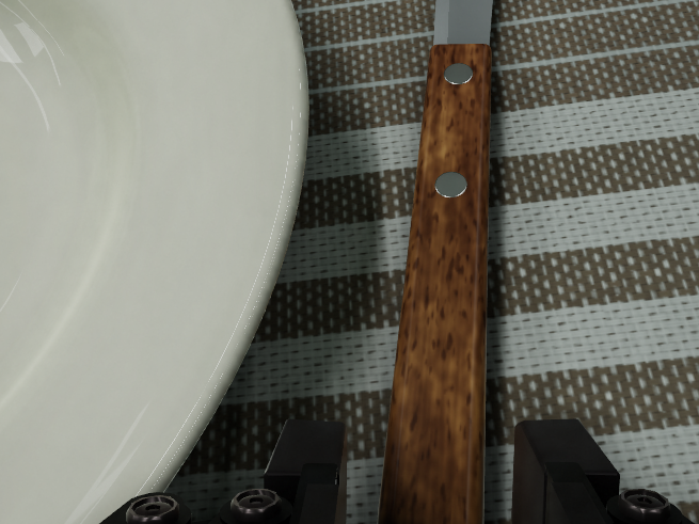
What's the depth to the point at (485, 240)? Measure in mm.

roughly 132mm

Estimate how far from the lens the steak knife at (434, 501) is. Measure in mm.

roughly 110mm

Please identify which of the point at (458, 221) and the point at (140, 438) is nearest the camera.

the point at (140, 438)

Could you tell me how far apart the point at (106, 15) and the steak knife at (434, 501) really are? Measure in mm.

roughly 116mm

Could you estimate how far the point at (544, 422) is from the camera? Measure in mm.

roughly 101mm

